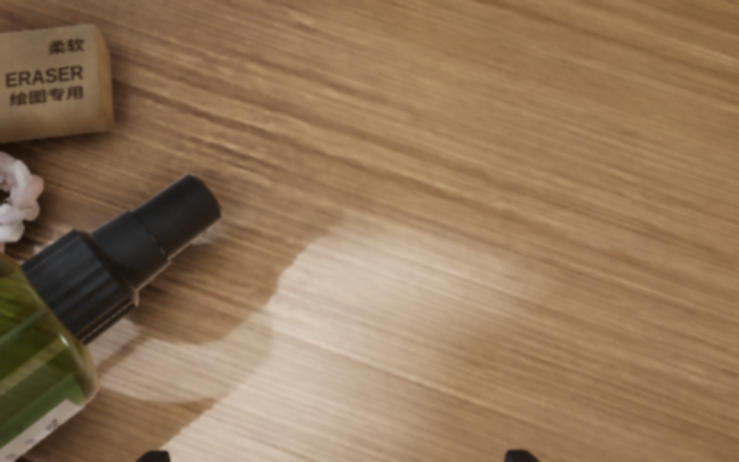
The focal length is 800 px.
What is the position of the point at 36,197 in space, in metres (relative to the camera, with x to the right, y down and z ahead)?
(-0.081, -0.008, 0.196)

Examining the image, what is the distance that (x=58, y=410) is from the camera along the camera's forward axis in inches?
6.34

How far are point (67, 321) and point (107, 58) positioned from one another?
3.14 inches

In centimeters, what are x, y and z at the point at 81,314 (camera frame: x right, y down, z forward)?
(-5.9, 1.7, 16.5)

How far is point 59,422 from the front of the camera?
16.6 centimetres

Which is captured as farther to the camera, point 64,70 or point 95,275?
point 64,70

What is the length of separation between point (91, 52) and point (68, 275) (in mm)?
66

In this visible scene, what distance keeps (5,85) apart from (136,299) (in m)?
0.07

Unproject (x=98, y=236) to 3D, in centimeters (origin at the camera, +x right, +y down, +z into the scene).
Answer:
(-5.8, 0.1, 17.1)

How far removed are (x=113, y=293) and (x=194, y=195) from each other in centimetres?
2.7

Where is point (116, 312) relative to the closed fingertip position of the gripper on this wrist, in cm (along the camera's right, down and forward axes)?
(-4.9, -1.9, 5.7)

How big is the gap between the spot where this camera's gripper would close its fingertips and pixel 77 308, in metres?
0.08

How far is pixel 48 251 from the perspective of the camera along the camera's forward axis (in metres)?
0.17

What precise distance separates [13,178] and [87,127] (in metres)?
0.02

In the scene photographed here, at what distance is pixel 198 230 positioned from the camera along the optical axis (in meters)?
0.18

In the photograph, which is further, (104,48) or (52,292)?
(104,48)

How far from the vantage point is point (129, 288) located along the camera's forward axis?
17.0 cm

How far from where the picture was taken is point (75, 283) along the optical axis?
0.16 meters

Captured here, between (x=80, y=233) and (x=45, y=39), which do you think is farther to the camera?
(x=45, y=39)

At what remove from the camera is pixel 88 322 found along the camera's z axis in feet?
0.55

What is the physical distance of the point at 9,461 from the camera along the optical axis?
6.42 inches

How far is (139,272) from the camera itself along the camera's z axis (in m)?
0.17
